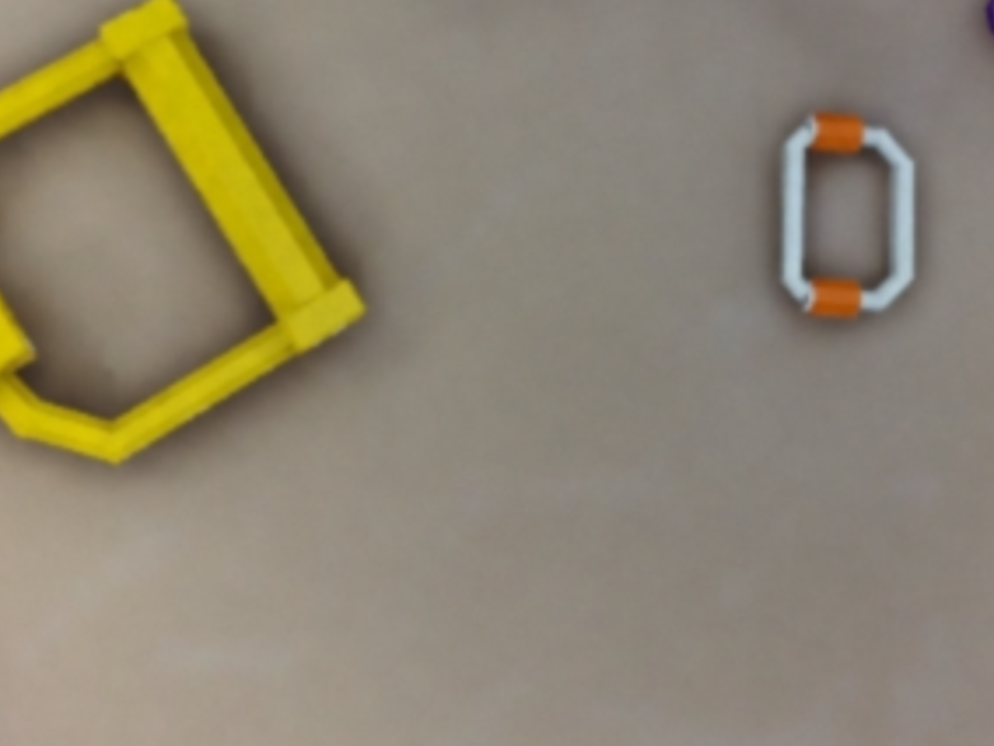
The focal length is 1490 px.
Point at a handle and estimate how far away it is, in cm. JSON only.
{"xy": [222, 169], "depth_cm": 36.9}
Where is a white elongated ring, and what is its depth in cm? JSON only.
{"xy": [904, 208], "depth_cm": 41.4}
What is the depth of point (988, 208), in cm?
42.5
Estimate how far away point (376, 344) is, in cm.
39.1
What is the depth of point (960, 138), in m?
0.426
